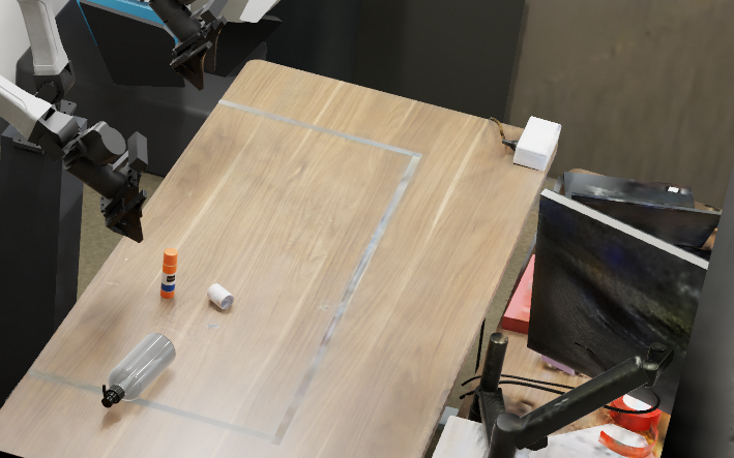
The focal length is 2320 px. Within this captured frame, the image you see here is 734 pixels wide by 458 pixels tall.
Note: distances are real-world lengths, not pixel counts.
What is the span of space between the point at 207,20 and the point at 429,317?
74.6cm

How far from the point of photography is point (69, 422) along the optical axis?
4166 millimetres

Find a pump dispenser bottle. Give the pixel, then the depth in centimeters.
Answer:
(141, 365), 421.7 centimeters

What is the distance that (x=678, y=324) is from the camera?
4.088m

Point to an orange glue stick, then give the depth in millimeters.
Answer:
[168, 274], 4467 millimeters

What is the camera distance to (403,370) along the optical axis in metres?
4.405

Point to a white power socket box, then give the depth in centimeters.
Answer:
(541, 139), 505.9 centimeters

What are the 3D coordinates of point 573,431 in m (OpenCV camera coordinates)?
(0.393, 0.387, 4.424)

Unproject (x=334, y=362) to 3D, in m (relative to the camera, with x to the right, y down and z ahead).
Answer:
(-0.061, 0.253, 4.401)

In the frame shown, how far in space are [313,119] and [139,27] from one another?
102.6cm

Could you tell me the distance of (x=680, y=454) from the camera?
363.0cm

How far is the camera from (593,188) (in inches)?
201.18

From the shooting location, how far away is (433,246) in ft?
15.599

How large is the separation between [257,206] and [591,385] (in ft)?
3.295

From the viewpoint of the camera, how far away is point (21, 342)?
520.1cm

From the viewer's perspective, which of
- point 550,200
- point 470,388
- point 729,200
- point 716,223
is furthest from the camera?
point 716,223

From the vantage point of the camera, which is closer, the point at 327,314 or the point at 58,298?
the point at 327,314

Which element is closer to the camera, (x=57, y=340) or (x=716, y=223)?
(x=57, y=340)

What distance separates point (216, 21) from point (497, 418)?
1110 millimetres

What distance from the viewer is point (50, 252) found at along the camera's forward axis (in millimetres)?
5040
